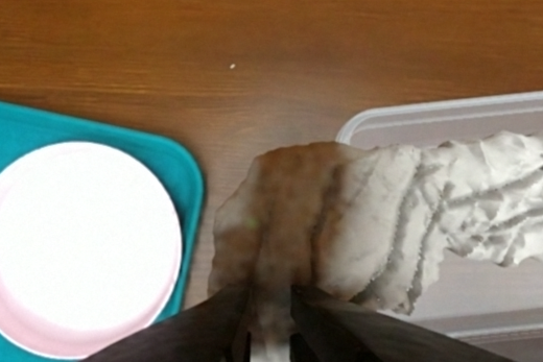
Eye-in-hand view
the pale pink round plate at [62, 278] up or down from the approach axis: Down.
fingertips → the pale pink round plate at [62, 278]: 237 mm.
